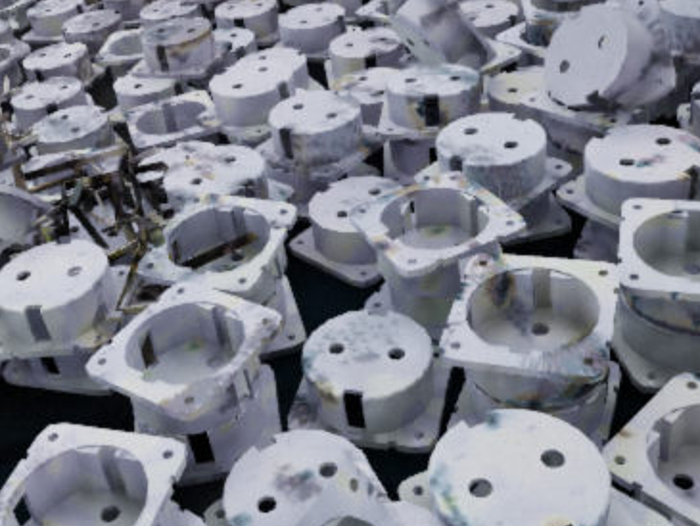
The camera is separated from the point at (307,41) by 50.8 centimetres.
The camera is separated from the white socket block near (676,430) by 25.2 centimetres.
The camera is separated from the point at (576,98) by 34.5 centimetres.
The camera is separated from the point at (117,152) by 36.3 centimetres.
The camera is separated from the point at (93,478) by 24.1 centimetres.
